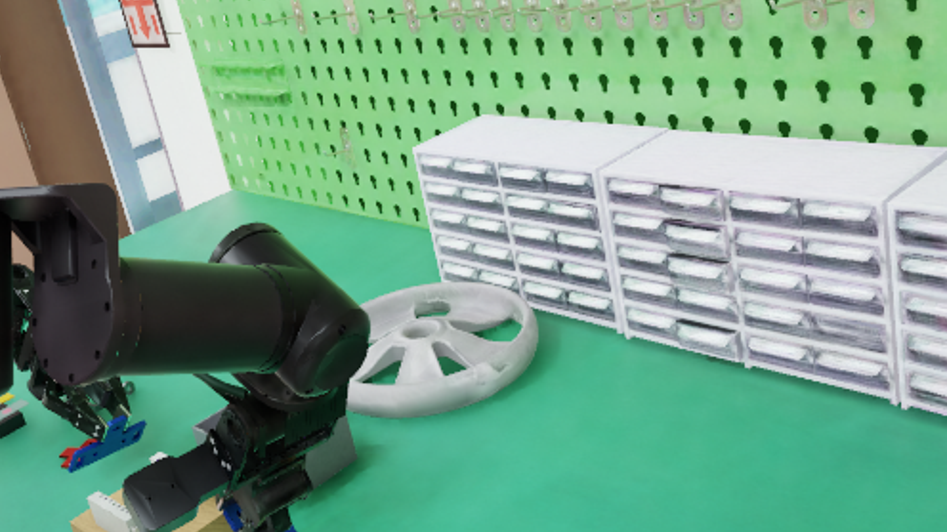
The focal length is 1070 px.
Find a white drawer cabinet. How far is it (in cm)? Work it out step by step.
Location: (749, 227)
Opposite edges: (605, 211), (891, 270)
Size in the image = √((891 − 605)² + (270 − 211)²) = 292 px
Real size ≈ 32.7 cm
Distance = focal length × real size / size in the image = 1070 × 32.7 / 292 = 119.8 cm
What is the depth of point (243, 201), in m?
2.234
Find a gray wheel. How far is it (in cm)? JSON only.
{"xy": [417, 372], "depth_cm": 131.5}
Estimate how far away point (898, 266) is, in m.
1.009
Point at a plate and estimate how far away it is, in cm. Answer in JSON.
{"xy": [104, 450], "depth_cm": 124.8}
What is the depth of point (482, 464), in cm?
114.2
